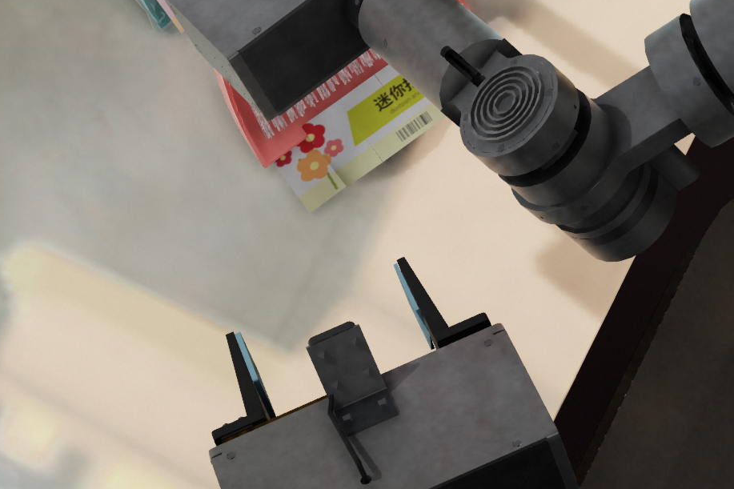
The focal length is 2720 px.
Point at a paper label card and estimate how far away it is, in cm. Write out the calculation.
Pixel: (402, 122)
Edges: (333, 103), (377, 165)
Span in the image = √((377 − 333)² + (165 − 103)²) = 76 px
Actual span ≈ 4.0 cm
Distance = focal length × actual span ÷ span in the image = 2720 × 4.0 ÷ 76 = 143.2 cm
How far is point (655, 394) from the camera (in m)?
1.75
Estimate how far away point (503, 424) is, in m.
1.23
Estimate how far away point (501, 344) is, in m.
1.27
